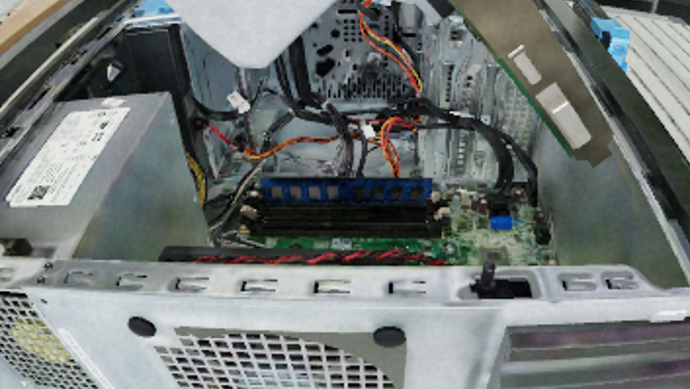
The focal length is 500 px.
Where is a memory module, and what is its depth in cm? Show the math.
Location: (388, 188)
Edge pixels: (261, 189), (431, 189)
Apparent size = 431 − 261 = 170 px
True size ≈ 13.3 cm
Depth = focal length × true size / apparent size = 500 × 13.3 / 170 = 39.1 cm
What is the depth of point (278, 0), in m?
0.197
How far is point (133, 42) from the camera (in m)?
0.325
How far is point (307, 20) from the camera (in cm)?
20.7
